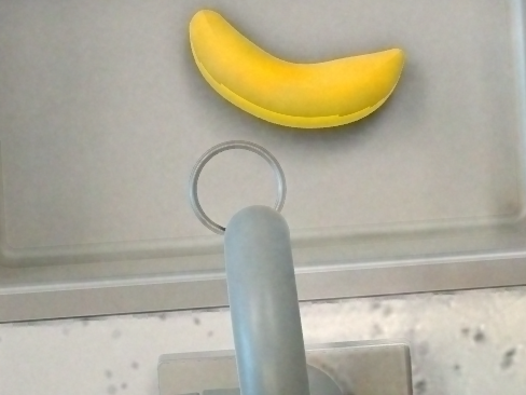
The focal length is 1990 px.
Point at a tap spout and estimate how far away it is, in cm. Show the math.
Location: (255, 228)
Edges: (229, 306), (298, 297)
Size in pixels = sqrt((298 - 229)^2 + (306 - 297)^2) = 70 px
Actual size ≈ 1.9 cm
Depth = focal length * actual size / size in pixels = 1990 * 1.9 / 70 = 54.0 cm
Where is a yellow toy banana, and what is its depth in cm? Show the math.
Location: (272, 82)
Edges: (194, 57), (388, 97)
Size in pixels = sqrt((388 - 194)^2 + (97 - 57)^2) = 198 px
Actual size ≈ 7.8 cm
Depth = focal length * actual size / size in pixels = 1990 * 7.8 / 198 = 78.4 cm
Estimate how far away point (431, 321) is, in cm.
73.9
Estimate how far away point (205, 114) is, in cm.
80.3
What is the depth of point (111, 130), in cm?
80.0
